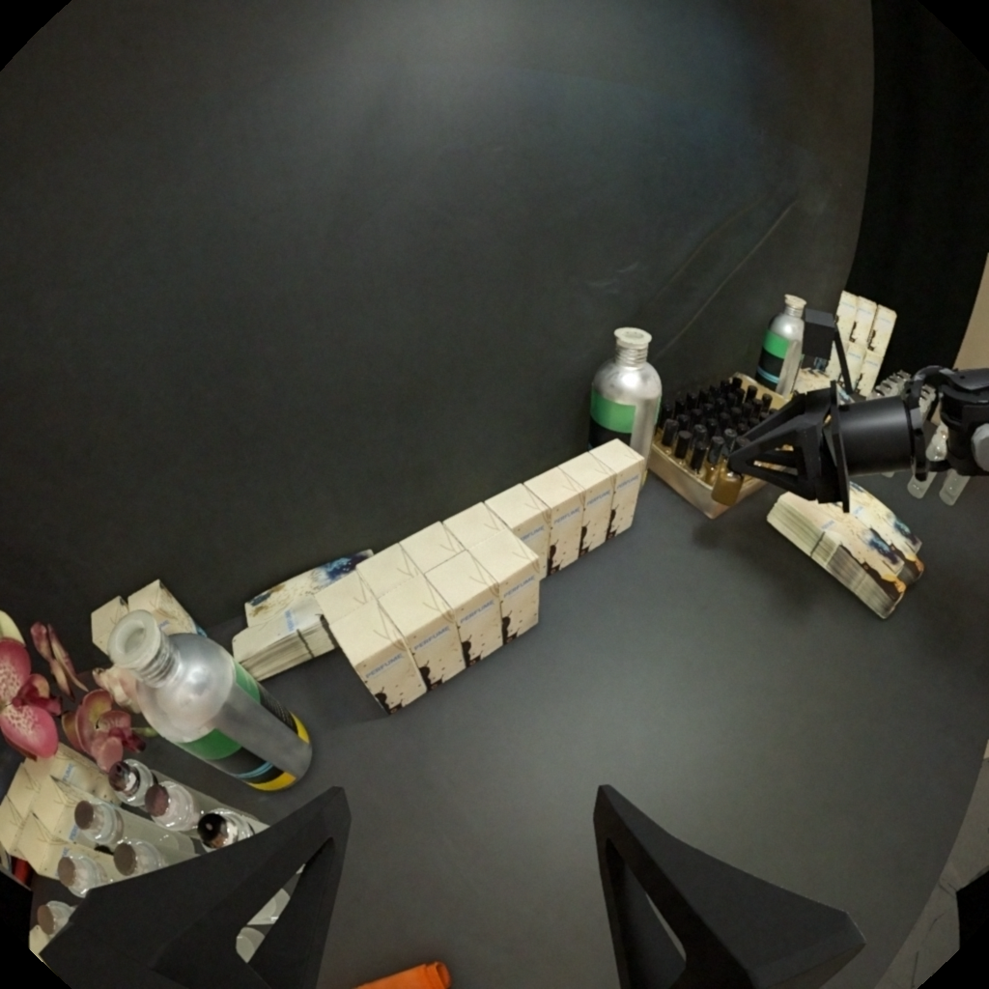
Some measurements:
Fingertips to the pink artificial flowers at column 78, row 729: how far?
34.1 centimeters
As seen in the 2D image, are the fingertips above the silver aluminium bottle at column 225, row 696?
no
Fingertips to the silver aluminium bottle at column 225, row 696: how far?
17.7 centimeters
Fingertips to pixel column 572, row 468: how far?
31.8 centimeters
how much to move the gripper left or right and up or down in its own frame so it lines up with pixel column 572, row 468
right 7.5 centimeters and up 6.6 centimeters
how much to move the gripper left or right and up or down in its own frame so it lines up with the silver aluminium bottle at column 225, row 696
left 14.2 centimeters and down 4.2 centimeters
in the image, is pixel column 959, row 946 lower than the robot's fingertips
yes
